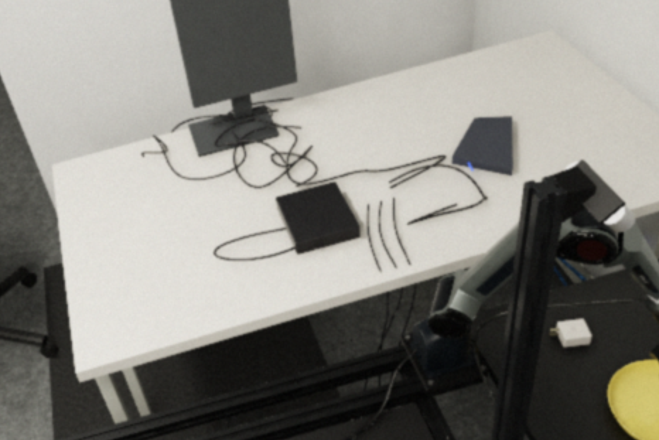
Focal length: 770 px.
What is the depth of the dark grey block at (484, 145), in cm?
168.0
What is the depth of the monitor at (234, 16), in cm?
179.2
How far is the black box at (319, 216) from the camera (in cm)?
165.5
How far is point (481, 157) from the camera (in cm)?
172.0
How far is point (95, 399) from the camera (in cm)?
234.8
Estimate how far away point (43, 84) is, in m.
2.399
